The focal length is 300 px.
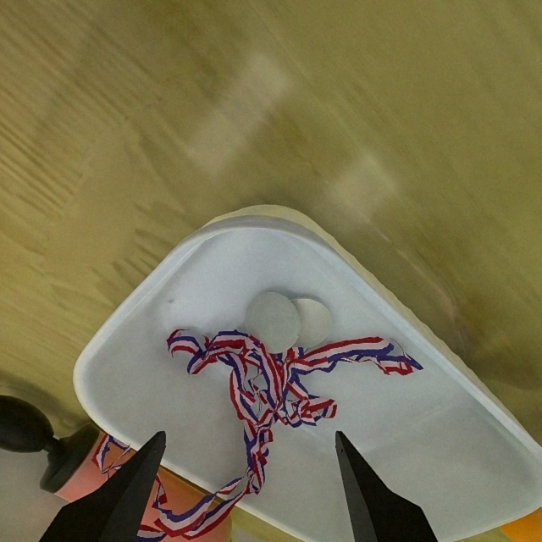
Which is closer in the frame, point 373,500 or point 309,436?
point 373,500

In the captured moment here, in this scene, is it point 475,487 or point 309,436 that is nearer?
point 475,487

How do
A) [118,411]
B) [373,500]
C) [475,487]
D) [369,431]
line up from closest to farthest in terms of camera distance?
[373,500] → [118,411] → [475,487] → [369,431]

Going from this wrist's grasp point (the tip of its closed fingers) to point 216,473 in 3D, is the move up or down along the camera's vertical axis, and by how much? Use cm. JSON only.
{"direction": "down", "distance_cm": 6.8}

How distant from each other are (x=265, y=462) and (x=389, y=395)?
0.108m

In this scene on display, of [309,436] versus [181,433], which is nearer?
[181,433]

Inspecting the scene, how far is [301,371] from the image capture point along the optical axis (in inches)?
7.70

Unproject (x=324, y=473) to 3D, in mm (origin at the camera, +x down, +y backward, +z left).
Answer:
(167, -244, -44)

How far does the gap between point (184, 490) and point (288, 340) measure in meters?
0.211

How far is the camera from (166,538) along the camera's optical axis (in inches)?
10.14

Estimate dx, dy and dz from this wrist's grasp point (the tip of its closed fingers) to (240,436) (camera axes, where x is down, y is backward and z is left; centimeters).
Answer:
(6.0, -10.7, 1.5)

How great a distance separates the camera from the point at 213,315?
0.676ft

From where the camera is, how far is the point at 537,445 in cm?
14.7

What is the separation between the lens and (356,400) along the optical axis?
23.6 centimetres

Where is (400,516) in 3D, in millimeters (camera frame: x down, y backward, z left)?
(55, -66, -29)

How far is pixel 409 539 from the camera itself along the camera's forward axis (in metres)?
0.061

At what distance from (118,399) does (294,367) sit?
10.7 centimetres

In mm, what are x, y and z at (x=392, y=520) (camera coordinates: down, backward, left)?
(55, -65, -27)

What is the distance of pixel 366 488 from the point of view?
0.074 metres

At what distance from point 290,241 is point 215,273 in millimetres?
53

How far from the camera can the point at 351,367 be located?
221 millimetres

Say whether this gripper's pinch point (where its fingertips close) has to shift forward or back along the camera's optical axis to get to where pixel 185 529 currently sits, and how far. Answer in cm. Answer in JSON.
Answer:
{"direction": "forward", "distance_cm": 4.4}

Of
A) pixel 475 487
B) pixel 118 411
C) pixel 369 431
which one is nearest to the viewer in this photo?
pixel 118 411

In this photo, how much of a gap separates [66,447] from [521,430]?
308 mm

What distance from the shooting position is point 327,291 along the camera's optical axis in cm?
19.3

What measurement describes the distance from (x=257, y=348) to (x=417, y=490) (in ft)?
0.534

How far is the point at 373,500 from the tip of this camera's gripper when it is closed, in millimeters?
47
